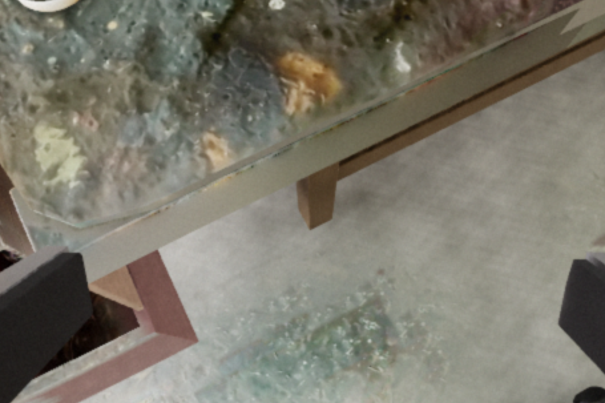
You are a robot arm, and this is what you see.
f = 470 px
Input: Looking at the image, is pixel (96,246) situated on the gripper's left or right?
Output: left
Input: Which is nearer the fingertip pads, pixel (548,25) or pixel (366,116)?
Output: pixel (366,116)
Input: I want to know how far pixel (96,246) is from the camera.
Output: 14.4 inches
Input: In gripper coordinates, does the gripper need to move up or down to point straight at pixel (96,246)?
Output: down
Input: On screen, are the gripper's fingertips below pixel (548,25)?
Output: yes
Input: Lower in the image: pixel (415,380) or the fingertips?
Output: pixel (415,380)
